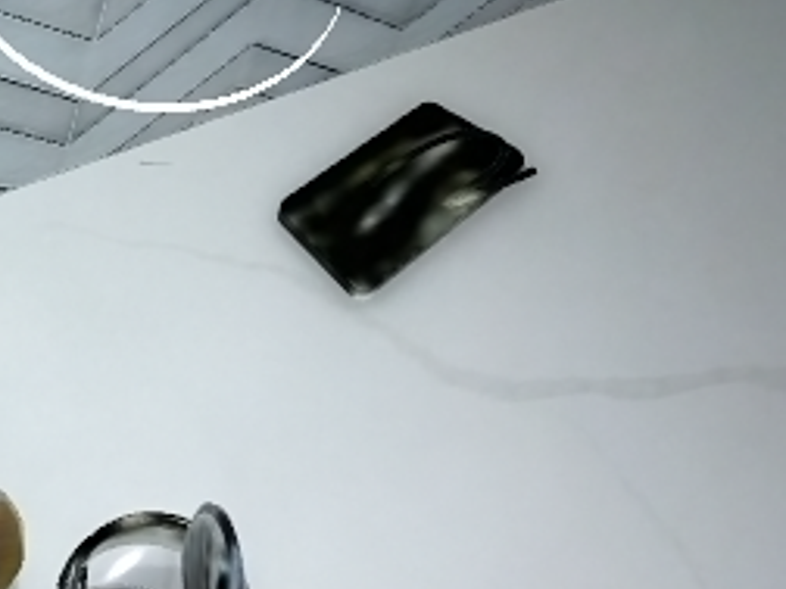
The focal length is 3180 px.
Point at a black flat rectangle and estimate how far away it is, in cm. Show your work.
Pixel: (407, 225)
Endpoints: (357, 146), (434, 242)
Apparent size = √((434 − 357)² + (242 − 146)²) = 123 px
True size ≈ 9.8 cm
Depth = focal length × true size ÷ apparent size = 3180 × 9.8 ÷ 123 = 253.4 cm
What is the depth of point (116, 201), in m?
2.467
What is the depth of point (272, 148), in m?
2.506
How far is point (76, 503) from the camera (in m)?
2.343
